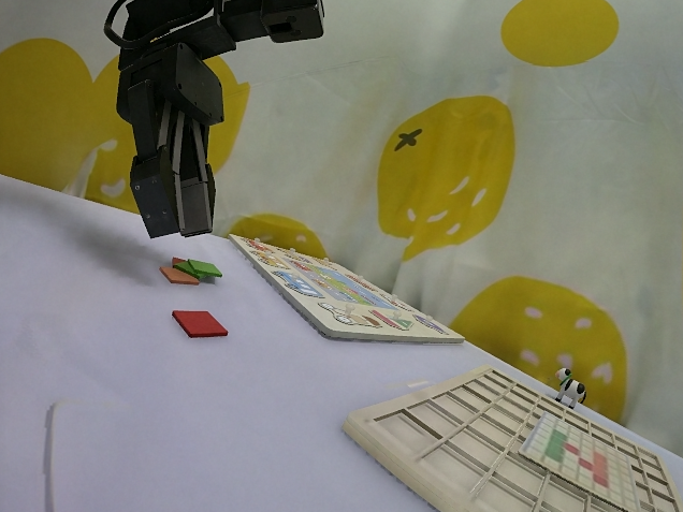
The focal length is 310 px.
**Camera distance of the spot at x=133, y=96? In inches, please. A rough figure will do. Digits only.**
6

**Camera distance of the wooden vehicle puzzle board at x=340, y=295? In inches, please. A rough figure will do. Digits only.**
14

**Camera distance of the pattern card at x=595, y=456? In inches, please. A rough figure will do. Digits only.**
5

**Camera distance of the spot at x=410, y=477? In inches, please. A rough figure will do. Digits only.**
4

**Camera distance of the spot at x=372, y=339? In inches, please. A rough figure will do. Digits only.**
10

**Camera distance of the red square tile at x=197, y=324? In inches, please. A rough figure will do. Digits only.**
6

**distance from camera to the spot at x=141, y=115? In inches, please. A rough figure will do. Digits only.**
6

